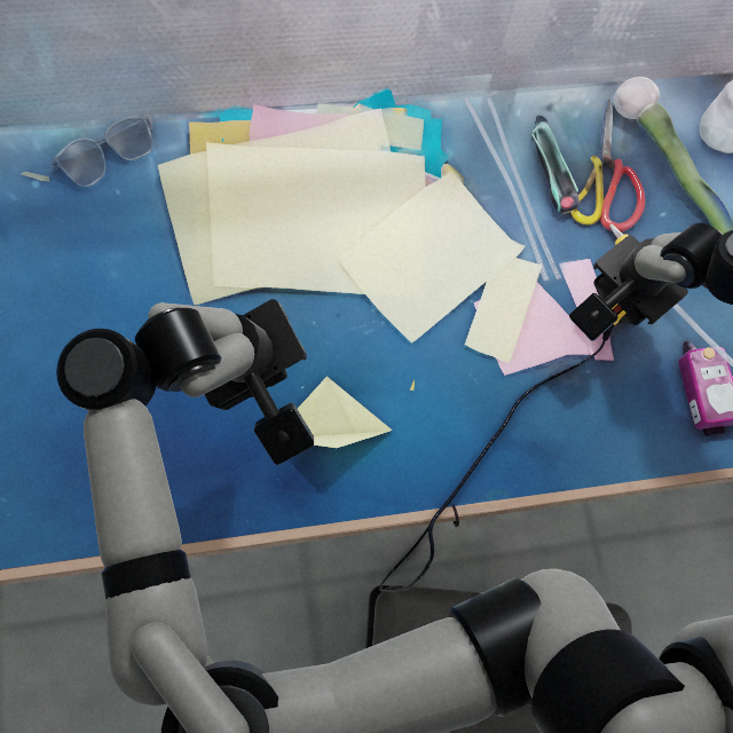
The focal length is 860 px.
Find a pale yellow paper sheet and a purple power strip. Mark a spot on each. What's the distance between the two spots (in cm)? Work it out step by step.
Pale yellow paper sheet: at (496, 320), depth ~ 112.2 cm
Purple power strip: at (715, 402), depth ~ 107.5 cm
Offset across the image ~ 28.6 cm
Depth offset = 112.2 - 107.5 = 4.7 cm
Distance = sqrt(offset across the image**2 + depth offset**2) = sqrt(28.6**2 + 4.7**2) = 29.0 cm
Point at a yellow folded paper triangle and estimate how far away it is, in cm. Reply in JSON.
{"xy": [347, 425], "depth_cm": 105.8}
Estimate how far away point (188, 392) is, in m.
0.70
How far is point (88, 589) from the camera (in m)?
1.68
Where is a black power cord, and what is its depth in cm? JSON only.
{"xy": [434, 518], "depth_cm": 102.0}
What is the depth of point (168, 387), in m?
0.70
